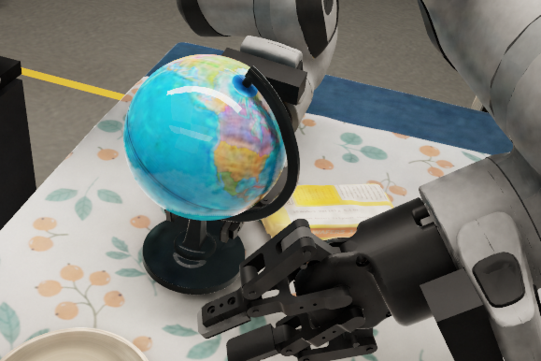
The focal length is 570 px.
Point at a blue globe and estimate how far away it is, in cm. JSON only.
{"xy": [193, 132], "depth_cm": 42.3}
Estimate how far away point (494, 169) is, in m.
0.346
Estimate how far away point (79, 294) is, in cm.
53.2
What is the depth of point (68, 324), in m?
0.505
